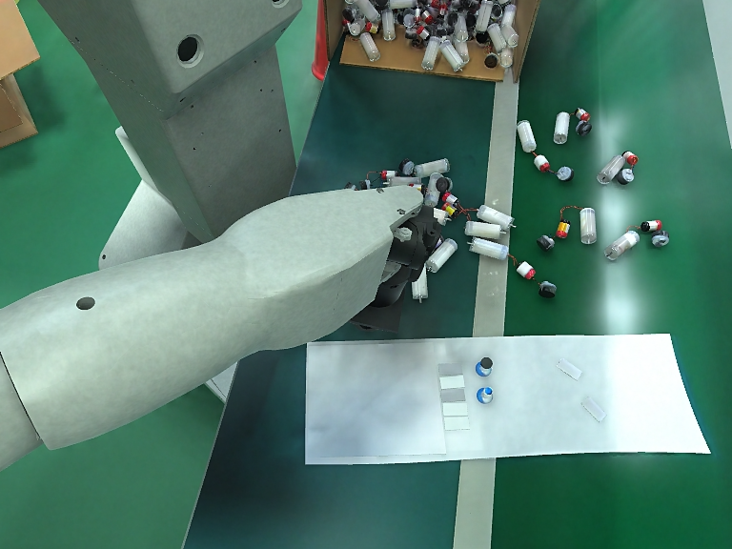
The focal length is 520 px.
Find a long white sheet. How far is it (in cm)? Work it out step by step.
Location: (528, 392)
Edges: (504, 336), (507, 456)
Apparent span = √((507 − 504)² + (456 − 336)²) = 120 px
True span ≈ 15.0 cm
Distance = focal length × true span / apparent span = 520 × 15.0 / 120 = 65.0 cm
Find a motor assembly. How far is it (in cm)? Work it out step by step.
Location: (612, 253)
Edges: (607, 258), (635, 232)
Apparent span = √((635 − 607)² + (258 − 232)²) = 38 px
True span ≈ 5.3 cm
Distance = focal length × true span / apparent span = 520 × 5.3 / 38 = 72.5 cm
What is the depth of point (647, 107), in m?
0.889
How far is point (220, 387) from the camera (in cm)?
115.9
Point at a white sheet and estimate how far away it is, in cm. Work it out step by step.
Location: (361, 410)
Edges: (308, 402), (439, 398)
Apparent span = √((439 − 308)² + (402 − 398)²) = 131 px
True span ≈ 16.1 cm
Distance = focal length × true span / apparent span = 520 × 16.1 / 131 = 63.9 cm
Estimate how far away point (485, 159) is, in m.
0.829
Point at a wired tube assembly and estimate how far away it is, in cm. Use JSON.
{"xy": [525, 134], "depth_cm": 83.1}
